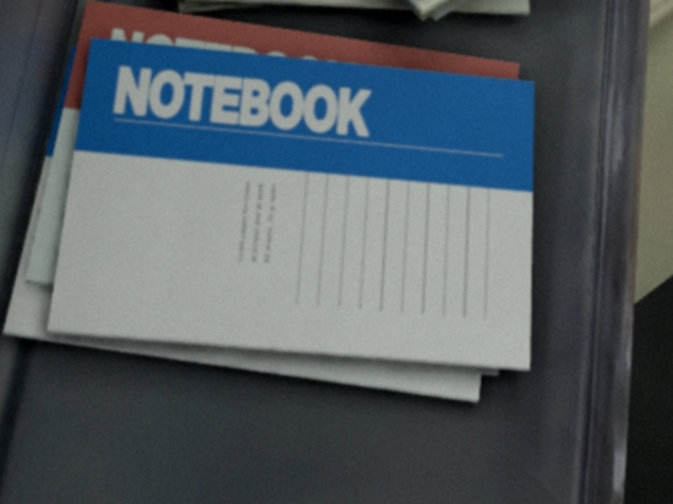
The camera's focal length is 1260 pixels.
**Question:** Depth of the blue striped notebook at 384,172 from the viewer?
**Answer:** 68.7 centimetres

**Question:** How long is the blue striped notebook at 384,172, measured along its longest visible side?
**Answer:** 24.7 centimetres

